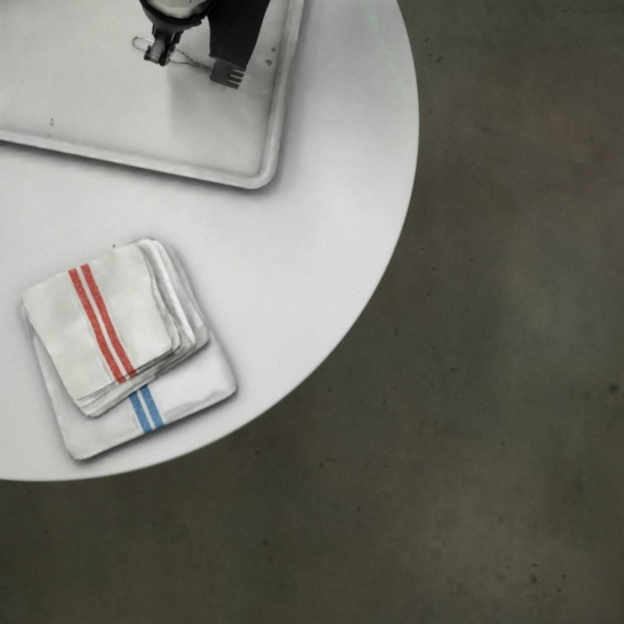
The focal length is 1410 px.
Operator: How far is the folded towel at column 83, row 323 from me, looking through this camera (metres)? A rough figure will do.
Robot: Its depth is about 1.6 m.
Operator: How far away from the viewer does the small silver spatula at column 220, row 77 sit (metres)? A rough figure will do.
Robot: Estimated at 1.7 m.
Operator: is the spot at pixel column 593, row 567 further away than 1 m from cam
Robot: yep
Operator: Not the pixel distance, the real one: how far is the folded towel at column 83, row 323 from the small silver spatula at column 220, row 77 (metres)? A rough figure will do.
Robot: Roughly 0.3 m in a straight line.
